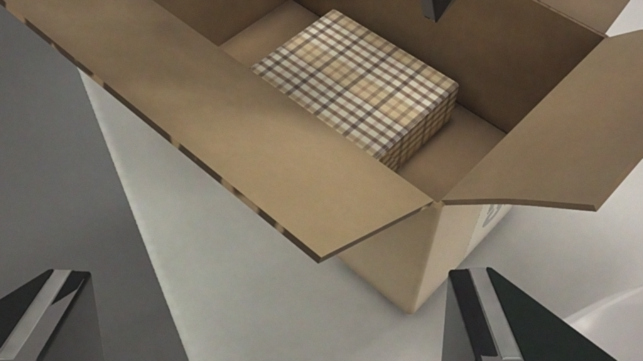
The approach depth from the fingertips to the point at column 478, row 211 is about 19.1 cm.
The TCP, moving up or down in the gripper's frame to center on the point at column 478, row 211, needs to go 7.5 cm down.
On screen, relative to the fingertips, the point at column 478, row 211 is higher.
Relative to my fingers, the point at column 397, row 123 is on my right.
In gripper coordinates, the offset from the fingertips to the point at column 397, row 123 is 5.0 cm right, 5.4 cm down and 25.9 cm forward.
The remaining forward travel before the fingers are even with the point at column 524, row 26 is 25.9 cm.
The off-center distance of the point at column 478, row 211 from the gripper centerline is 8.2 cm right.
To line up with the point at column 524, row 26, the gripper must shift right.
